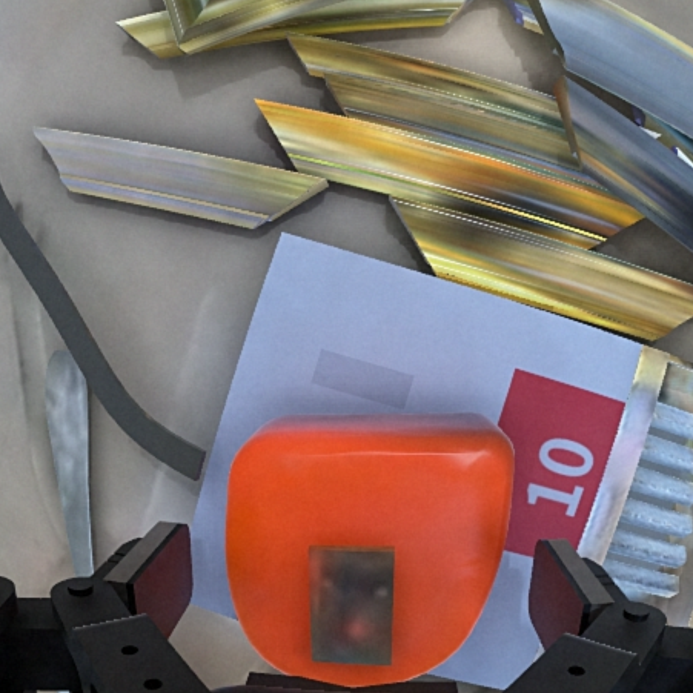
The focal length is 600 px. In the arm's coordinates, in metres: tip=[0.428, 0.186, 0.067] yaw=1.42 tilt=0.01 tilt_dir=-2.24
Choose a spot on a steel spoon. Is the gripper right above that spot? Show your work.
Steel spoon: pixel (74, 466)
Spot straight below the gripper: (364, 524)
Error right in the picture ≈ -0.108 m
Error up in the picture ≈ 0.003 m
Picture right, in the arm's axes = (cos(yaw), sin(yaw)) = (cos(1.42), sin(1.42)) = (0.150, 0.989)
Picture up, in the arm's axes = (-sin(yaw), cos(yaw)) = (-0.989, 0.150)
Move = error right * picture right + error up * picture up = -0.108 * (0.150, 0.989) + 0.003 * (-0.989, 0.150) = (-0.019, -0.106) m
New position = tip + move = (0.428, 0.186) + (-0.019, -0.106) = (0.409, 0.080) m
Length of the move = sqrt((-0.019)^2 + (-0.106)^2) = 0.108 m
Lined up (within 0.02 m)? 0.108 >= 0.02, so no
